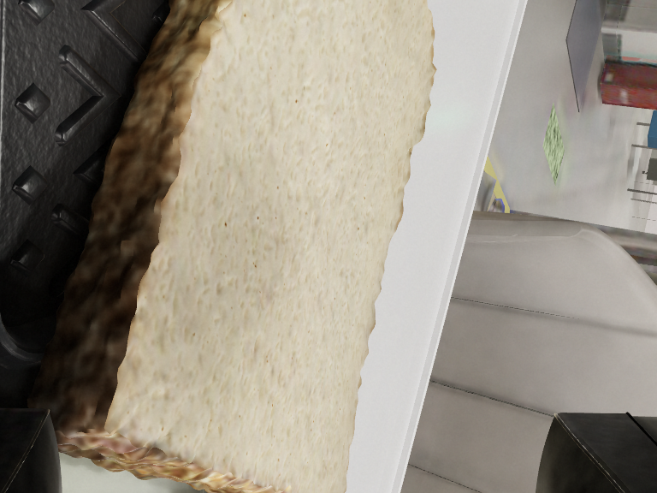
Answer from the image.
Prompt: what depth is the point at (x=511, y=239) at
Response: 122.3 cm

Prompt: Depth reading at the point at (x=506, y=358)?
Response: 130.7 cm

Prompt: Please compute the straight-line distance between the point at (x=511, y=239) and the point at (x=336, y=228).
Response: 103.7 cm

Prompt: Roughly how far is the point at (x=165, y=448) from the point at (x=288, y=210) in the actual scene?
Response: 5.7 cm

Prompt: How far is the point at (x=377, y=127) to the point at (x=245, y=478)?
Response: 8.9 cm

Prompt: Could you estimate how far the point at (x=245, y=478) is from the camera?
Response: 18.0 cm

Prompt: Taking the point at (x=165, y=448) as the closer one, how much farther is the point at (x=336, y=228)?
Response: 5.7 cm

